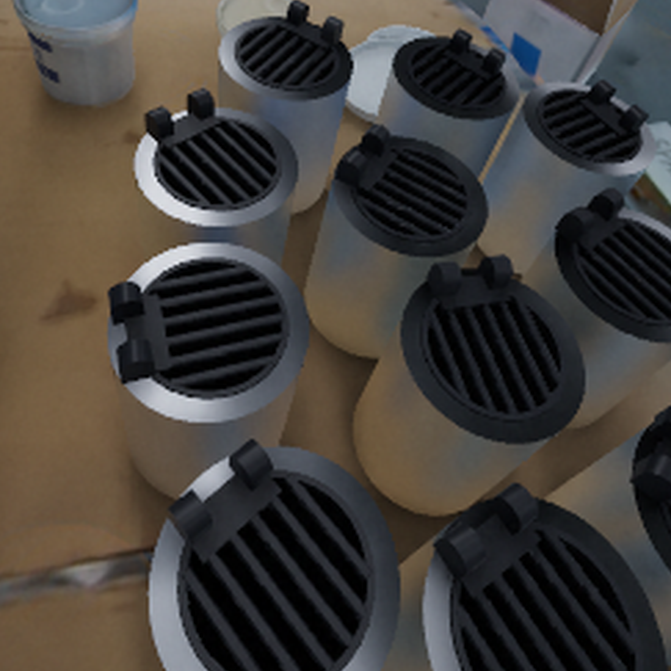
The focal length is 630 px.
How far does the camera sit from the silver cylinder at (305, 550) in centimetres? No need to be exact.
24 cm
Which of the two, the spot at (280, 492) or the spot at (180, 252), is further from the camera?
the spot at (180, 252)
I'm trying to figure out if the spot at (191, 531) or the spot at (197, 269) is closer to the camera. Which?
the spot at (191, 531)
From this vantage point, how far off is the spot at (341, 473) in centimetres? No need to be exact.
25 cm
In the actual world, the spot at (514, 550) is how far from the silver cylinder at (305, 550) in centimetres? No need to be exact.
7 cm
